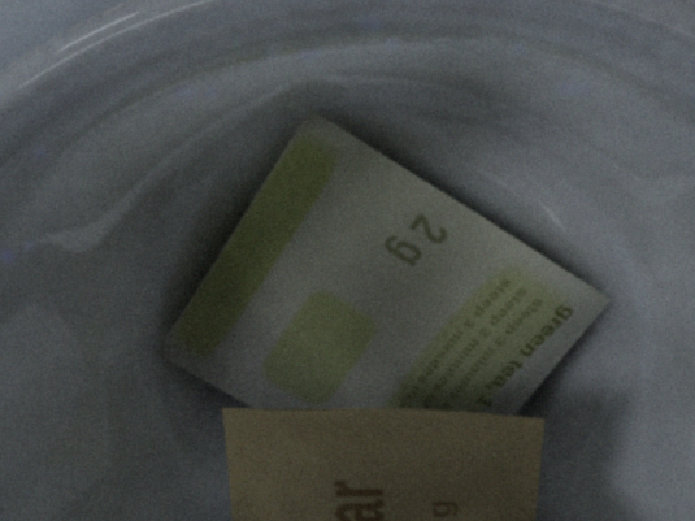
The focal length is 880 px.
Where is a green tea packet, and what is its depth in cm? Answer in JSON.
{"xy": [366, 252], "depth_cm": 15.2}
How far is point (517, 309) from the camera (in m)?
0.156
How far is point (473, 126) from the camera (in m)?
0.146
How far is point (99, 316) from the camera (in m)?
0.150
